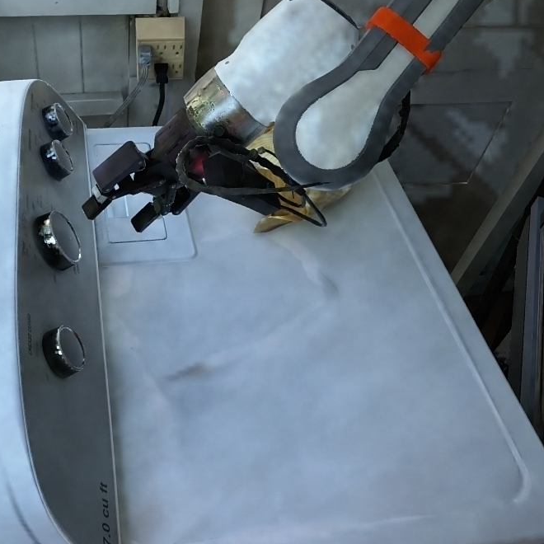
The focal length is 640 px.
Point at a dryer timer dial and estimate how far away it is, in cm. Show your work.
Position in the image: (65, 254)
Edge pixels: (45, 214), (71, 267)
Size in the image = √((71 - 45)² + (267 - 214)²) = 59 px
True size ≈ 6.8 cm
Distance = focal length × true size / size in the image = 640 × 6.8 / 59 = 73.8 cm
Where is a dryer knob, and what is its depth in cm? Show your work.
Position in the image: (57, 123)
Edge pixels: (49, 105), (65, 138)
Size in the image = √((65 - 49)² + (138 - 105)²) = 37 px
True size ≈ 5.0 cm
Distance = focal length × true size / size in the image = 640 × 5.0 / 37 = 86.5 cm
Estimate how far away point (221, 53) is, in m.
1.250
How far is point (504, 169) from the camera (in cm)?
164.8
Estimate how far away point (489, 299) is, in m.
1.853
